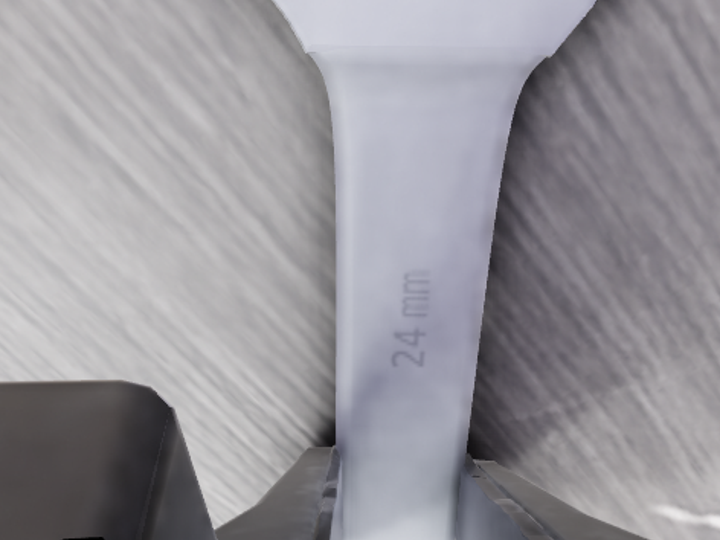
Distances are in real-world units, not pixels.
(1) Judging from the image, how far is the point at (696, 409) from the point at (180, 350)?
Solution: 8 cm
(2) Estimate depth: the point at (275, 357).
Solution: 12 cm
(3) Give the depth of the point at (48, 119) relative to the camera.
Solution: 11 cm
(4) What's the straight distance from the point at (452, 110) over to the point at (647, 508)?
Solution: 8 cm
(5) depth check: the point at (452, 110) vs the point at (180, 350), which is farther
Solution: The point at (180, 350)
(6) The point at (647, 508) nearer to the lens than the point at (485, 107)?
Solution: No
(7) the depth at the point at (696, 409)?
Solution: 13 cm
